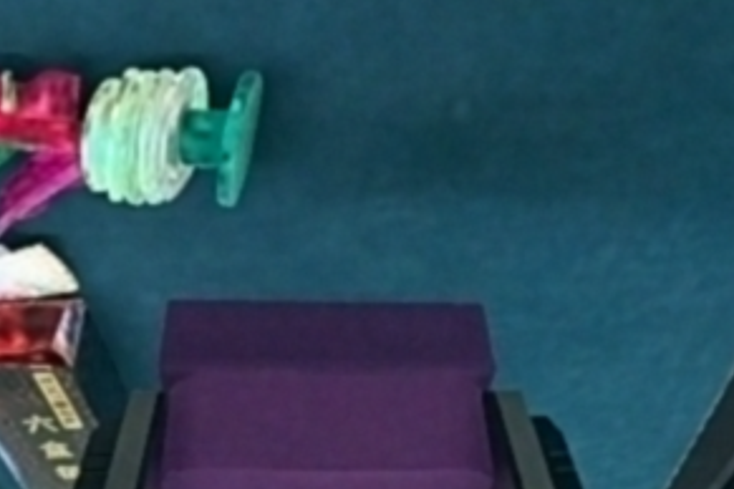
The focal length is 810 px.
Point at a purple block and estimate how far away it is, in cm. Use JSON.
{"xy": [311, 384], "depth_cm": 15.0}
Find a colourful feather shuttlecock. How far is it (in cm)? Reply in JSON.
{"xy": [162, 117], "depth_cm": 21.4}
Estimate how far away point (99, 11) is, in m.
0.223
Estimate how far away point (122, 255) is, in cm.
29.0
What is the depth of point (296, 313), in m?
0.160
